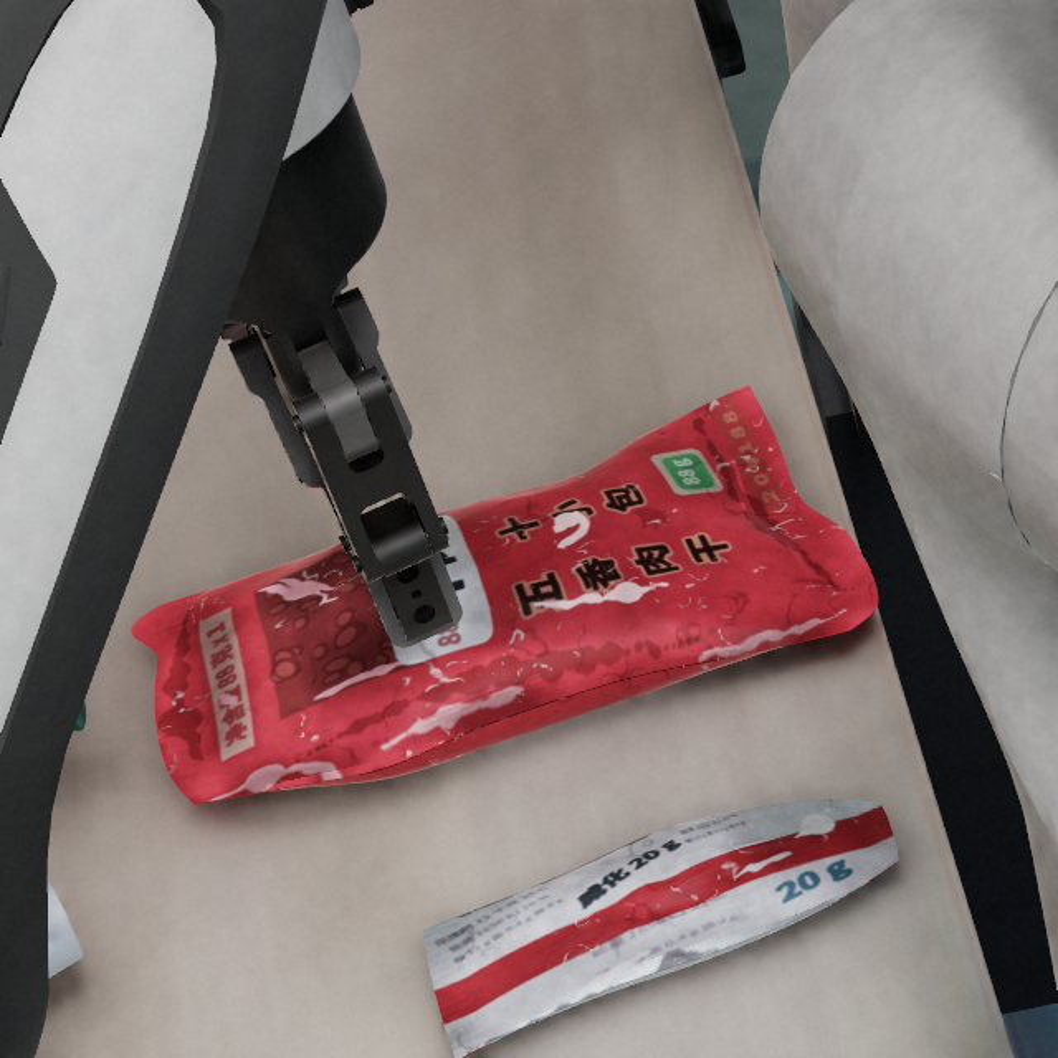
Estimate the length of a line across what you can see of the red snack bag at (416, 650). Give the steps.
True size ≈ 23.2 cm
Edge pixels: (160, 746), (806, 505)
Size in the image = sqrt((806 - 160)^2 + (746 - 505)^2) = 689 px
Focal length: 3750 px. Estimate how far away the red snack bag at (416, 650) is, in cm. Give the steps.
Depth = focal length * true size / size in the image = 3750 * 23.2 / 689 = 126.3 cm
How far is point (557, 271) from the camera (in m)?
1.418
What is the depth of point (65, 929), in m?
1.161
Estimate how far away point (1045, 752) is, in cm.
82.1
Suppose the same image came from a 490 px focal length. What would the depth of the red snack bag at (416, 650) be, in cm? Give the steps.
Depth = focal length * true size / size in the image = 490 * 23.2 / 689 = 16.5 cm
